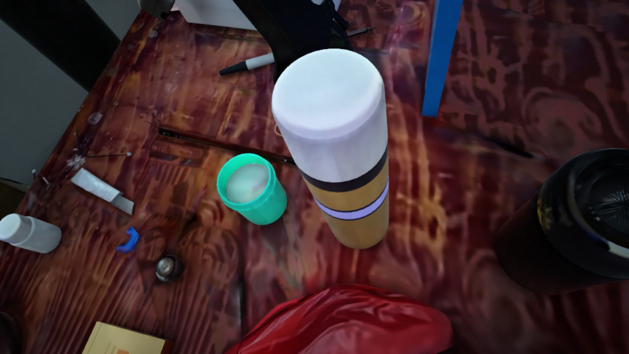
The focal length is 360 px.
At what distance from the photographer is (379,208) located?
0.297 meters

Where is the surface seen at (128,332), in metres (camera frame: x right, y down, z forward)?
(-0.198, 0.166, 0.382)

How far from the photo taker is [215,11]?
53.5 cm

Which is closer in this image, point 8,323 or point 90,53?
point 8,323

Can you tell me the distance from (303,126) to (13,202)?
40.37 inches

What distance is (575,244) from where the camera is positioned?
0.228 meters

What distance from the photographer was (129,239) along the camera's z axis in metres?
0.447

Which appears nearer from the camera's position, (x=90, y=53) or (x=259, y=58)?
(x=259, y=58)

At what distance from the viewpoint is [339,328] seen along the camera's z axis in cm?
31.2

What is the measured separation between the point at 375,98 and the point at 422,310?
230mm

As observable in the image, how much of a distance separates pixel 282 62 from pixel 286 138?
13.1 cm

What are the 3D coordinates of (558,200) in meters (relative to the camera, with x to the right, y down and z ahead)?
(0.160, 0.016, 0.236)

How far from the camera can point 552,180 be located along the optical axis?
0.248 meters

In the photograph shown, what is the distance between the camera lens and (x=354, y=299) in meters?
0.343

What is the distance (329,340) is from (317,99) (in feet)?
0.700

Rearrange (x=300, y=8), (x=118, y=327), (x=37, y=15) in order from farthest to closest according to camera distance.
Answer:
1. (x=37, y=15)
2. (x=118, y=327)
3. (x=300, y=8)

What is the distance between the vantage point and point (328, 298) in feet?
1.169
